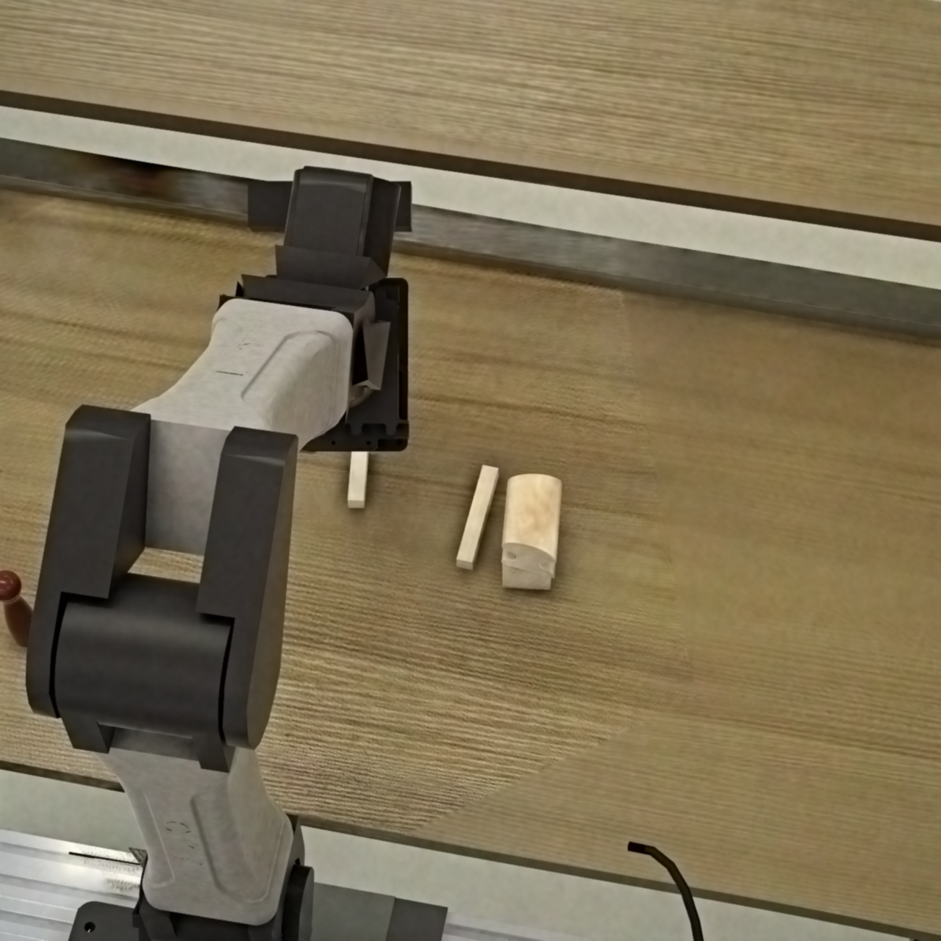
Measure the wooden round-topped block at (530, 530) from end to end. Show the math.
True span: about 5.7 cm
Edges: (527, 570), (535, 474)
Span in the image = sqrt((535 - 527)^2 + (570 - 474)^2) = 96 px
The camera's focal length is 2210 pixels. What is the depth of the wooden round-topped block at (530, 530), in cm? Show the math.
Depth = focal length * true span / span in the image = 2210 * 5.7 / 96 = 131.2 cm
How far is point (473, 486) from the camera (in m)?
1.38
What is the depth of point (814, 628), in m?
1.33
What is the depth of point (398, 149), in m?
1.35
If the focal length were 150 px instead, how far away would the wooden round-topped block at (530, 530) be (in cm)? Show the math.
Depth = focal length * true span / span in the image = 150 * 5.7 / 96 = 8.9 cm
